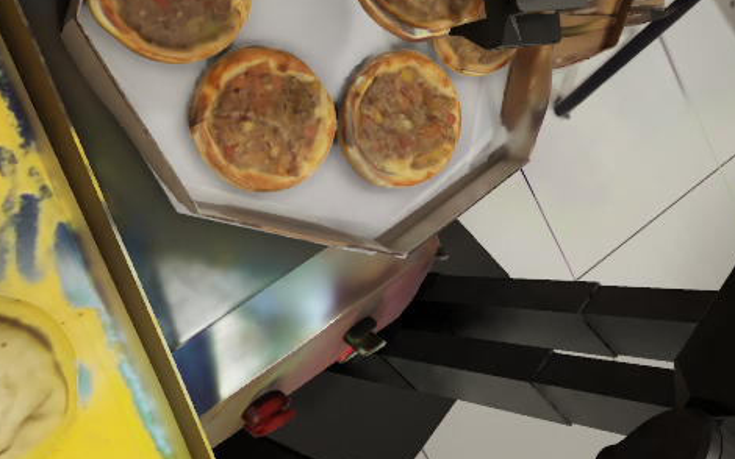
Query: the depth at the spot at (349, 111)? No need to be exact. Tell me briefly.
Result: The spot at (349, 111) sits 0.77 meters from the camera.
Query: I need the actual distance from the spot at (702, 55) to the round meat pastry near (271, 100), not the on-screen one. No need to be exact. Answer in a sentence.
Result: Measured in 3D, the distance from the spot at (702, 55) to the round meat pastry near (271, 100) is 1.93 meters.
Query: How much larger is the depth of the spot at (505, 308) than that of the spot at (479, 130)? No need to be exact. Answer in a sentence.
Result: The spot at (505, 308) is farther from the camera than the spot at (479, 130) by 0.38 meters.
